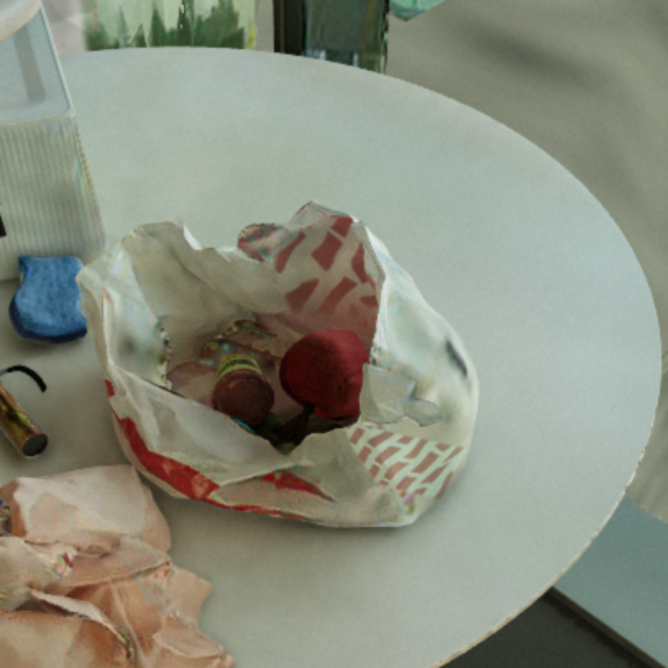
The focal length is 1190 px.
Operator: Answer this for the image: the crumpled pink sheet at (43, 642) closer to the camera than the small yellow tub at (235, 396)? Write 1 for yes and 0 for no.
Robot: 1
Operator: Give me the depth of the blue kitchen sponge at (33, 317). Reply in plain English.
Robot: I'd say 108.3 cm.
Operator: I need the actual distance from the blue kitchen sponge at (33, 317) to the crumpled pink sheet at (43, 642), not the on-screen one. Reply in plain English.
Robot: About 38.5 cm, straight-line.
Operator: How far is pixel (396, 105) beyond pixel (222, 532) as seen from the camera? Reply in plain English.
Robot: 50.5 cm, approximately.
